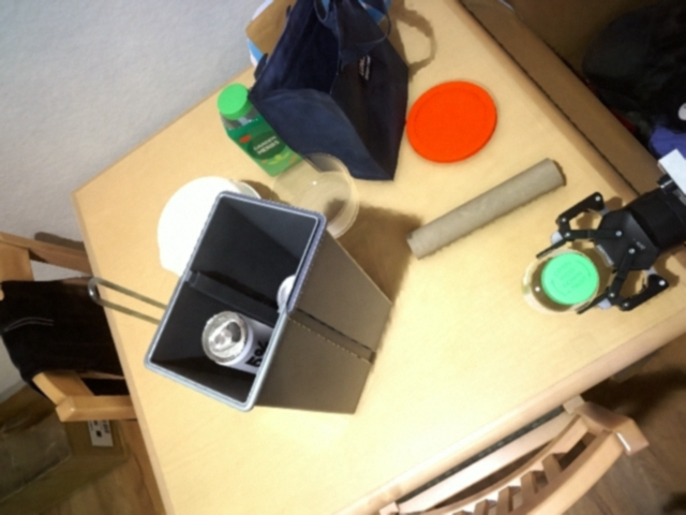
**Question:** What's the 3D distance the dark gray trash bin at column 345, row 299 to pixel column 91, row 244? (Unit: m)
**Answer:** 0.718 m

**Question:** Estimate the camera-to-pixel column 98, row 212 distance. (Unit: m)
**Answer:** 1.225 m

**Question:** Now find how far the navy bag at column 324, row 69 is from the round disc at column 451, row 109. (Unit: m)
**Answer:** 0.238 m

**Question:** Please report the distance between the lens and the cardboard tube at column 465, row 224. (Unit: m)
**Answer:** 0.881 m

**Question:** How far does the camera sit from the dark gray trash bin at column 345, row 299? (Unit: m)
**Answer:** 0.734 m

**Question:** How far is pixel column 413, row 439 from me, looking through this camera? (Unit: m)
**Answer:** 0.845 m

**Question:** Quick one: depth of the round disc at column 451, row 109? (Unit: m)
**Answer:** 0.989 m

